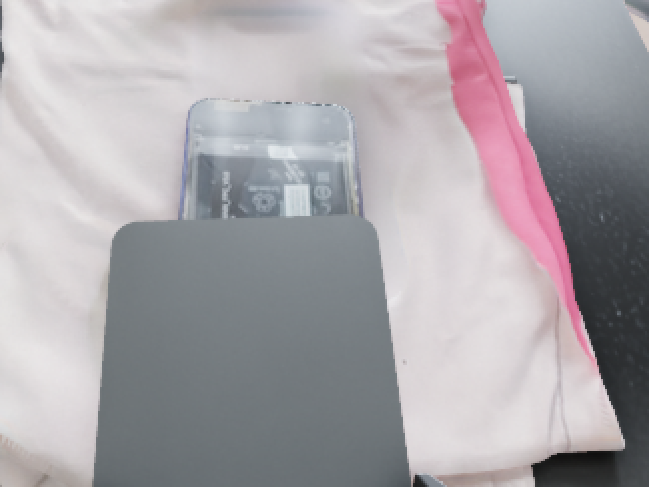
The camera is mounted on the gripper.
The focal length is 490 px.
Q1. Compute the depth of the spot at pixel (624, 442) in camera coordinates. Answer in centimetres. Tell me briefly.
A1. Seen from the camera, the spot at pixel (624, 442) lies at a depth of 18.5 centimeters.

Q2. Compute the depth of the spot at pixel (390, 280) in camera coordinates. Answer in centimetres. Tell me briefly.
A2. Seen from the camera, the spot at pixel (390, 280) lies at a depth of 20.1 centimeters.

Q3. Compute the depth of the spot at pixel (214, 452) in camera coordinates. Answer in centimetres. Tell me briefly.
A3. Seen from the camera, the spot at pixel (214, 452) lies at a depth of 10.5 centimeters.

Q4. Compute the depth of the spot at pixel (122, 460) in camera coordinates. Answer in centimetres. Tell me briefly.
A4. Seen from the camera, the spot at pixel (122, 460) lies at a depth of 10.1 centimeters.

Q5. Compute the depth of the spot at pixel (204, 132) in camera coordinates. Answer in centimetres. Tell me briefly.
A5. Seen from the camera, the spot at pixel (204, 132) lies at a depth of 21.4 centimeters.

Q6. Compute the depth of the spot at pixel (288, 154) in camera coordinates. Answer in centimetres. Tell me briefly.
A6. Seen from the camera, the spot at pixel (288, 154) lies at a depth of 21.6 centimeters.

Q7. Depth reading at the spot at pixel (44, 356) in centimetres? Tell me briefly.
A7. The z-distance from the camera to the spot at pixel (44, 356) is 15.3 centimeters.

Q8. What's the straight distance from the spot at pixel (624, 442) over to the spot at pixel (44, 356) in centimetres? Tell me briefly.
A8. Straight-line distance, the spot at pixel (624, 442) to the spot at pixel (44, 356): 20.4 centimeters.

